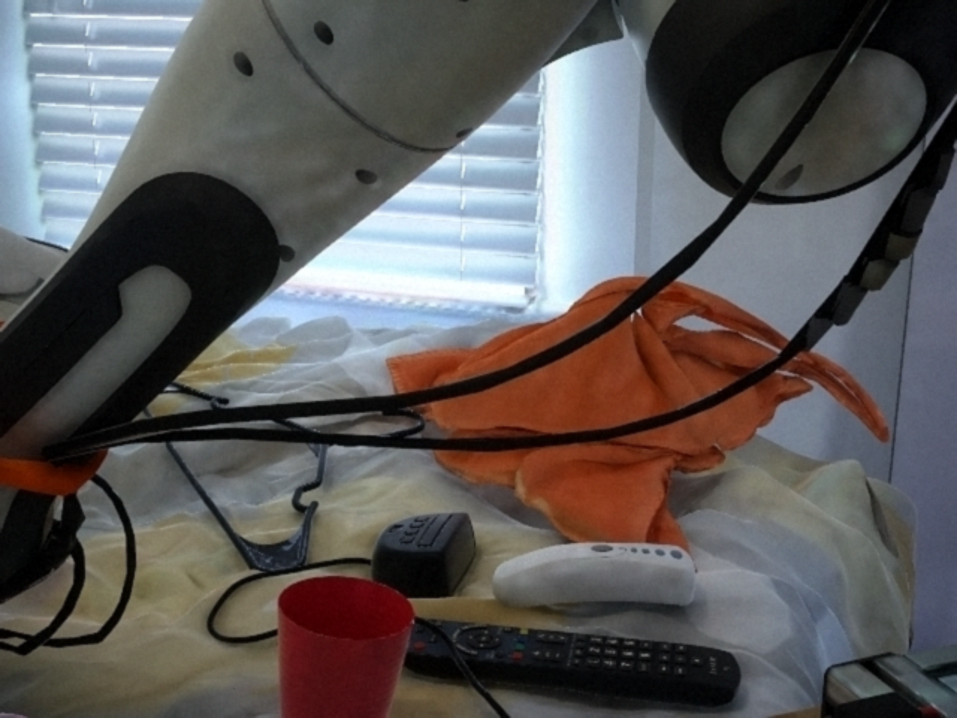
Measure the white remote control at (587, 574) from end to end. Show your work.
True span ≈ 13.6 cm
Endpoints: (493, 575), (695, 573)
Apparent span = √((695 - 493)² + (575 - 573)²) = 202 px
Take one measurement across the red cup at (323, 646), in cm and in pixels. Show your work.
True span ≈ 7.1 cm
Endpoints: (278, 646), (408, 646)
Apparent span = 408 - 278 = 130 px
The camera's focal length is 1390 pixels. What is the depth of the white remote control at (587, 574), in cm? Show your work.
Depth = focal length × true span / apparent span = 1390 × 13.6 / 202 = 93.6 cm
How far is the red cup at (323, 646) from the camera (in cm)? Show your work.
Depth = focal length × true span / apparent span = 1390 × 7.1 / 130 = 75.9 cm
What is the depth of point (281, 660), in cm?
76.1
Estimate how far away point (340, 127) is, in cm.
50.3
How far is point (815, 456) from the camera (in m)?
1.967
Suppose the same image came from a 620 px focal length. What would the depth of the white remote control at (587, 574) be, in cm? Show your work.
Depth = focal length × true span / apparent span = 620 × 13.6 / 202 = 41.7 cm
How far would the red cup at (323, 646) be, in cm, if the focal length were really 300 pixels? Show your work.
Depth = focal length × true span / apparent span = 300 × 7.1 / 130 = 16.4 cm
